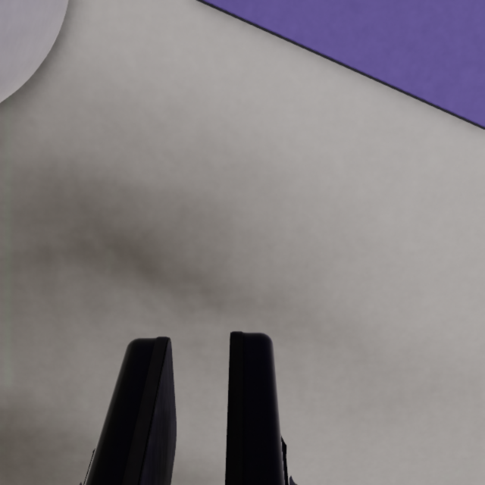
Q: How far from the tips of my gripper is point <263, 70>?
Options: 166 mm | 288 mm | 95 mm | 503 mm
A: 95 mm
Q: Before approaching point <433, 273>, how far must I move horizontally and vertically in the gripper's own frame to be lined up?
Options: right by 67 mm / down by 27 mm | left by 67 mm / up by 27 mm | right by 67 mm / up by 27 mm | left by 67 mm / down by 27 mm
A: right by 67 mm / down by 27 mm
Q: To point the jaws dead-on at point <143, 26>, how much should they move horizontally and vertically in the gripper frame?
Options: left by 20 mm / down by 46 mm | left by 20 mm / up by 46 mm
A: left by 20 mm / up by 46 mm
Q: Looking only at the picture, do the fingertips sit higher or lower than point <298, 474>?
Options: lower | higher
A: higher
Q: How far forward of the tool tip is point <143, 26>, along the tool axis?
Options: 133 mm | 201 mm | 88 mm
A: 88 mm
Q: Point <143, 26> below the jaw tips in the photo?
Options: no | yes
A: no
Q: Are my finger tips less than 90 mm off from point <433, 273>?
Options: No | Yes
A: No
